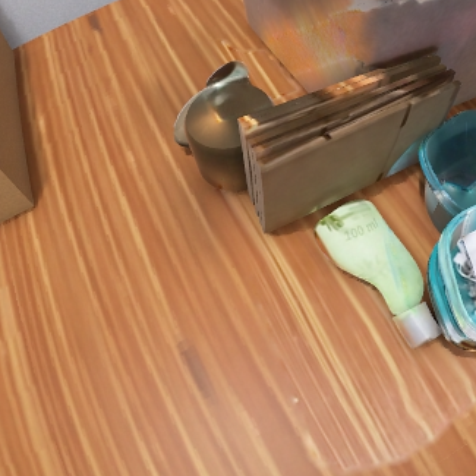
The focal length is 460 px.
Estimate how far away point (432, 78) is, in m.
0.39
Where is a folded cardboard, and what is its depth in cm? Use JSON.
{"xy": [381, 113], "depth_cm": 36.7}
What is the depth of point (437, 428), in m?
0.35
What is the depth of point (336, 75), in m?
0.47
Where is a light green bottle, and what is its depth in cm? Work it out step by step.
Position in the image: (339, 236)
Edge pixels: (353, 274), (399, 240)
Size in pixels = √((399 - 353)² + (274 - 240)²) = 57 px
True size ≈ 5.5 cm
Depth = focal length · true size / size in pixels = 460 · 5.5 / 57 = 44.4 cm
